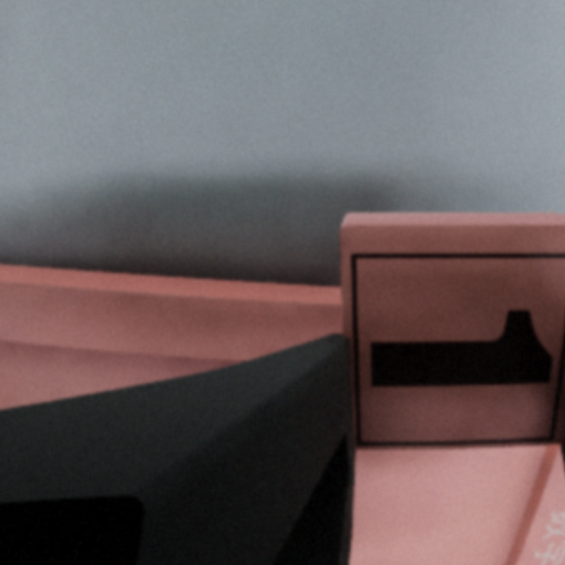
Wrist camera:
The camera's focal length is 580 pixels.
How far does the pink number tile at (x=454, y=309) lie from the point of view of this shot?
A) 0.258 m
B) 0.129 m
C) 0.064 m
C
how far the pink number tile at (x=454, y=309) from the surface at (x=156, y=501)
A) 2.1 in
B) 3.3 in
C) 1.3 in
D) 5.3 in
A
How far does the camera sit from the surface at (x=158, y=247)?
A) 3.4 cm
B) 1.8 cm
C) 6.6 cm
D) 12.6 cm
D
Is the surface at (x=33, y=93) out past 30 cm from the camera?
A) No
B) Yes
A
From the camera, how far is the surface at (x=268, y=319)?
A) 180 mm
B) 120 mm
B
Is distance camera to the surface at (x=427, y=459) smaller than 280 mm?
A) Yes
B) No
A
